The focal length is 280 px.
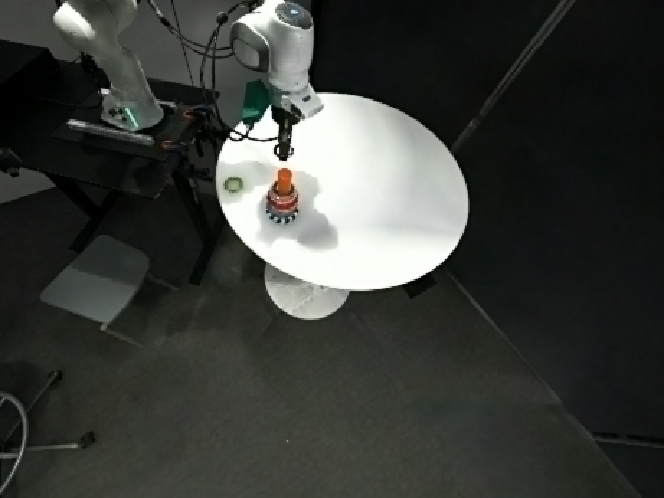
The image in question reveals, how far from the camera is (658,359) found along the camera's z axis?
1473mm

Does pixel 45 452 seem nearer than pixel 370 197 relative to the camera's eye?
No

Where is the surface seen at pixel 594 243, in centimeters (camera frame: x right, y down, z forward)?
(105.2, -5.4, 142.4)

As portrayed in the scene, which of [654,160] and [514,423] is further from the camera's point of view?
[514,423]

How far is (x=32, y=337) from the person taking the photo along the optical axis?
141.5 centimetres

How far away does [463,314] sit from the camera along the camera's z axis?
2101 millimetres

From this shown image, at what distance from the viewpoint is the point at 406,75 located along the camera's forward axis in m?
1.688

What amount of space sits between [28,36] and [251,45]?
1745mm

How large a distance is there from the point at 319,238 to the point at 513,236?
4.109 ft

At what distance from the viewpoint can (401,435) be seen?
67.49 inches

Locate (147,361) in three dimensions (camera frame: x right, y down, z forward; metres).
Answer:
(-1.097, 0.636, 1.527)

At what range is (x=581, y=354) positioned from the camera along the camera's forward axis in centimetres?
173.4

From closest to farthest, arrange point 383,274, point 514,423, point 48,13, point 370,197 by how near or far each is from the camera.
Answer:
point 383,274 → point 370,197 → point 48,13 → point 514,423

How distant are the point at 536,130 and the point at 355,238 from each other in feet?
3.373

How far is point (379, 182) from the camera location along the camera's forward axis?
1.039 m

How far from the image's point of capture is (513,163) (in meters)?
1.497

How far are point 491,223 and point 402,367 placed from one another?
972 mm

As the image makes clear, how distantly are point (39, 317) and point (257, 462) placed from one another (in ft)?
5.045

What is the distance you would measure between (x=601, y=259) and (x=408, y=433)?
4.018 feet

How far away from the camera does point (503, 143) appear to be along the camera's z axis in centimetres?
148.3

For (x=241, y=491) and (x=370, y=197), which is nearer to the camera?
(x=370, y=197)

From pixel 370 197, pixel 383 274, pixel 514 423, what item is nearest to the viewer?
pixel 383 274

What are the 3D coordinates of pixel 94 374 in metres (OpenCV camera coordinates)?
(-1.363, 0.695, 1.435)
